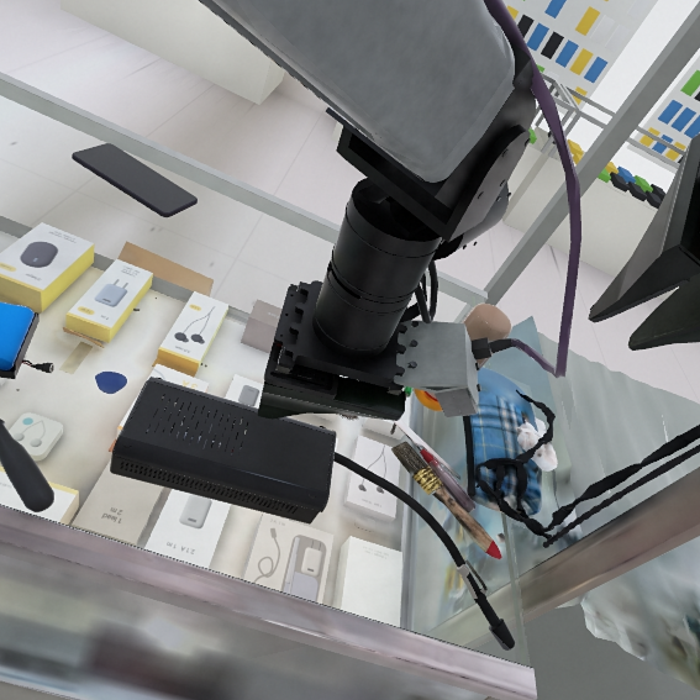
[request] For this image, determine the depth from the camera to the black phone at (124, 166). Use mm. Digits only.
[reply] 724
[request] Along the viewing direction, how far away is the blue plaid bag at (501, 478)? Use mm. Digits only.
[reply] 532
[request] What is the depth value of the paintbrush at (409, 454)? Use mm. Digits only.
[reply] 561
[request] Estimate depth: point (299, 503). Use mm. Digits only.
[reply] 433
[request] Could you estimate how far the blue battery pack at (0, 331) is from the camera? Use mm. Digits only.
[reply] 453
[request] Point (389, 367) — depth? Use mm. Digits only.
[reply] 344
